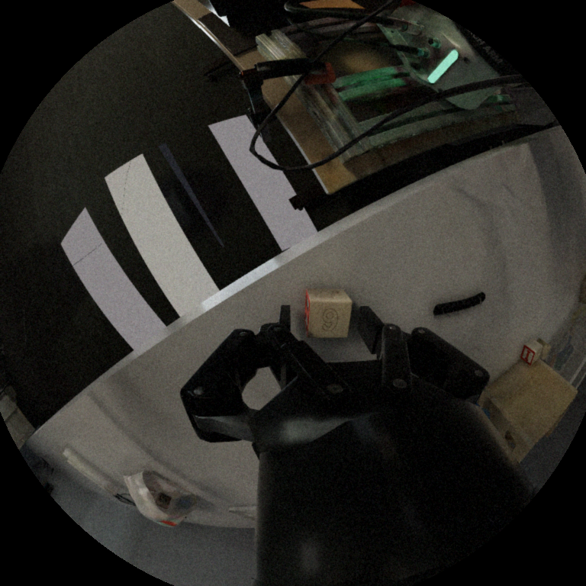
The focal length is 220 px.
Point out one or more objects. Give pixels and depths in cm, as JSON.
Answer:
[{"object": "letter block", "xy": [323, 306], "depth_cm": 14.8}, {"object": "white bag", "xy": [165, 496], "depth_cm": 28.8}, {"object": "small black strip", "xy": [474, 301], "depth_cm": 17.3}]

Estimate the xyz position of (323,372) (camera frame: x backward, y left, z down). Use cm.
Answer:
(-7.8, -1.2, 3.0)

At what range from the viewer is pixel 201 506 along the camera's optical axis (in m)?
0.379

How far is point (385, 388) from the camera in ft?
0.228

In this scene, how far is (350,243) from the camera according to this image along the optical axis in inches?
6.50

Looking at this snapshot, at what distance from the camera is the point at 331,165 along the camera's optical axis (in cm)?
25.5

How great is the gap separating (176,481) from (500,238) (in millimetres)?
725

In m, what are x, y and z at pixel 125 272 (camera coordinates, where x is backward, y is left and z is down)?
(-1.217, 1.183, -0.148)

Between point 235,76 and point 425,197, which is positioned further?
point 235,76

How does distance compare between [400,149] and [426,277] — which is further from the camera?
[400,149]

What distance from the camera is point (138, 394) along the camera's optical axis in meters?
0.217

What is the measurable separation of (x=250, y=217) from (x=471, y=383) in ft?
3.989

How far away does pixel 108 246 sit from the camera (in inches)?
45.32

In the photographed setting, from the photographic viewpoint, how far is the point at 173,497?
298mm

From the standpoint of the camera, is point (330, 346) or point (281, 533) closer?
point (281, 533)

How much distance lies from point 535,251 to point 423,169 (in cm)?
124.5

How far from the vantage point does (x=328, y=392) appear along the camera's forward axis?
0.068 metres

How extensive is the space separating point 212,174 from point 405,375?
4.311 ft
